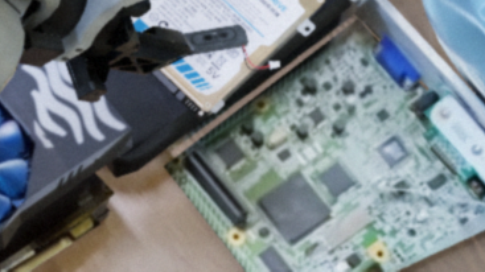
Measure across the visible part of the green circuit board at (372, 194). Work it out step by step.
Actual size ~ 12.7 cm
Edges: (270, 85), (428, 255)
Size in pixels = sqrt((428 - 270)**2 + (255 - 85)**2) = 232 px
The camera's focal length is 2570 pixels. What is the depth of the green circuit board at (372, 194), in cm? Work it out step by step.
Depth = focal length * actual size / size in pixels = 2570 * 12.7 / 232 = 140.7 cm
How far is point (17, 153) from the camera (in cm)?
131.4
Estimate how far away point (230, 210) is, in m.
1.372
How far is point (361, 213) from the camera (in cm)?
138.2
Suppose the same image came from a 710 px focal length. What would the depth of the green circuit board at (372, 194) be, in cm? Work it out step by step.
Depth = focal length * actual size / size in pixels = 710 * 12.7 / 232 = 38.9 cm
